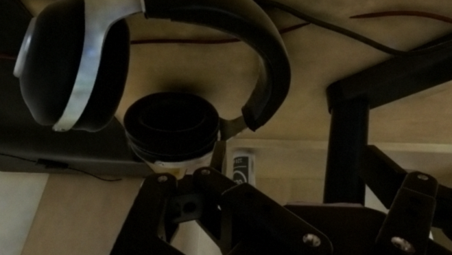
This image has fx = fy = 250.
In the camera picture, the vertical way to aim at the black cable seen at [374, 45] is up.
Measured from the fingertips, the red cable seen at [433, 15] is 15.7 centimetres away.
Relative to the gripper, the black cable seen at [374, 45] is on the right.
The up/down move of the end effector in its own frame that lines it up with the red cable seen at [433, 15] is 8.8 centimetres up.
